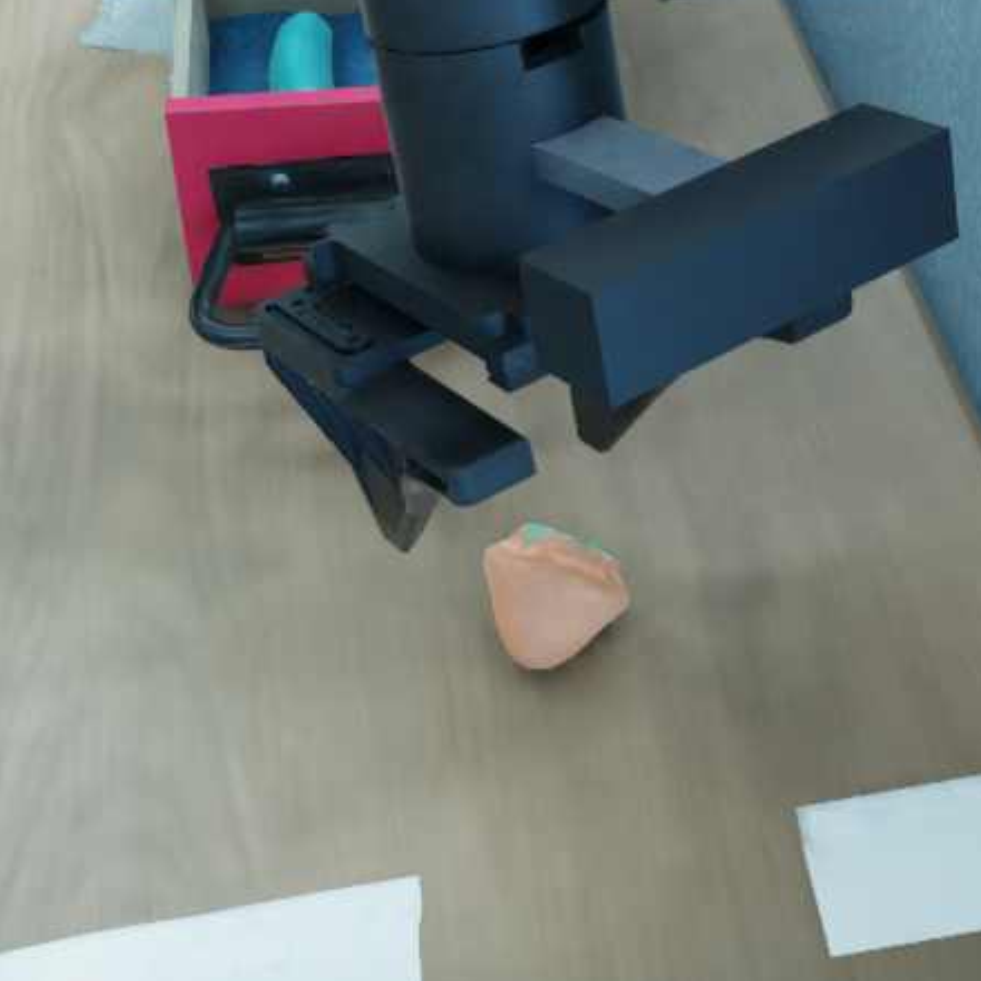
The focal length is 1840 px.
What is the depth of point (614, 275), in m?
0.349
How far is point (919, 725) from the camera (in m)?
0.517
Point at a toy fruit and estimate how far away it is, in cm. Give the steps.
Pixel: (558, 598)
Opposite edges: (538, 526), (575, 653)
Span in the image = √((575 − 538)² + (653 − 526)²) = 132 px
Physical span ≈ 3.8 cm
Depth = focal length × physical span / span in the image = 1840 × 3.8 / 132 = 53.0 cm
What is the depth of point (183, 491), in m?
0.605
